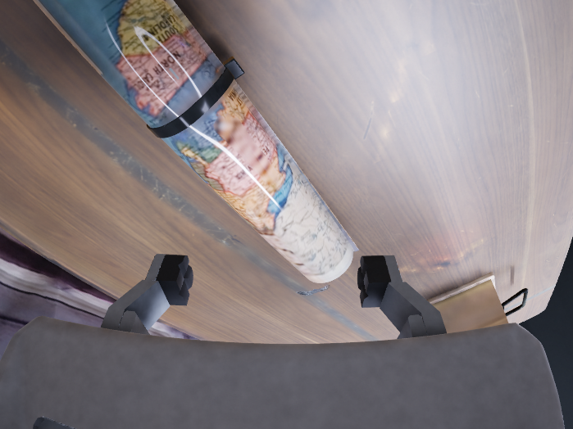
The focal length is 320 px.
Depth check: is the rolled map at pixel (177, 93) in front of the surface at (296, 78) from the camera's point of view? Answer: yes
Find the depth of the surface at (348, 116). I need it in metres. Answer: 0.250 m
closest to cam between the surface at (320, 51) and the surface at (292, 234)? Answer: the surface at (320, 51)
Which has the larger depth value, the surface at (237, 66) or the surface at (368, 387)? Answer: the surface at (237, 66)
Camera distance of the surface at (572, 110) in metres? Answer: 0.232 m
